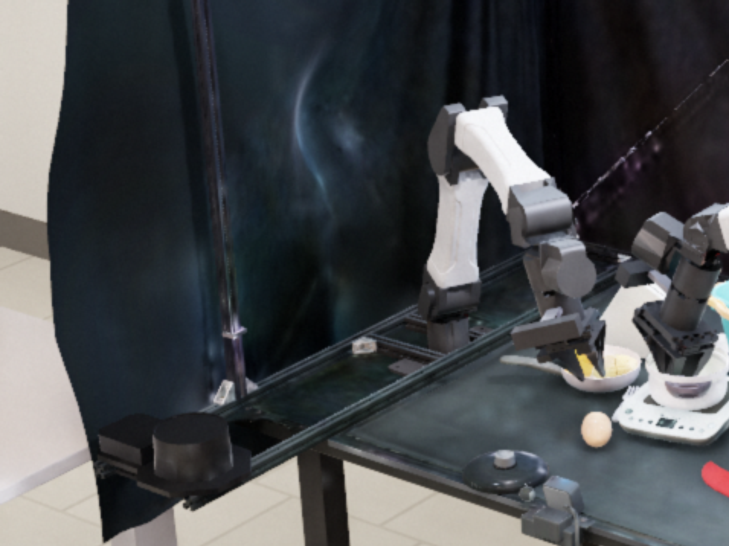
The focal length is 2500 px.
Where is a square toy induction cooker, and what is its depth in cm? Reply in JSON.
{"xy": [673, 423], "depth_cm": 343.1}
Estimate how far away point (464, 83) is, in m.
3.886
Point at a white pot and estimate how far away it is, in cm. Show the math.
Location: (667, 392)
Edges: (648, 383), (727, 376)
Size in pixels = √((727 − 648)² + (383 − 376)²) = 79 px
Real size ≈ 10.9 cm
Distance from the camera = focal length × real size ÷ size in pixels = 2500 × 10.9 ÷ 79 = 344.9 cm
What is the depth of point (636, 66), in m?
3.933
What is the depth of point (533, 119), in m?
4.045
